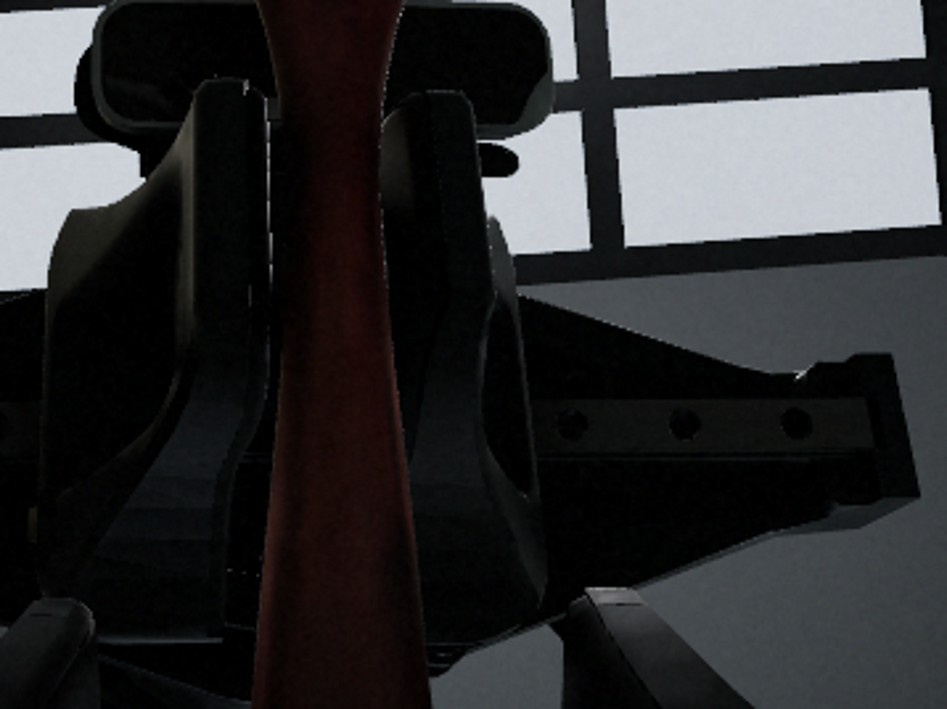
Input: which direction should the robot hand go, and how much, to face the surface at (287, 125) straight on
Measure in cm.
Output: Left 0.4 centimetres, up 3.8 centimetres
Input: Tell me if the surface at (498, 234) is further right than the fingers. Yes or no?
Output: Yes
Input: up or down in the picture so the gripper points at the surface at (498, 234)
Output: Up
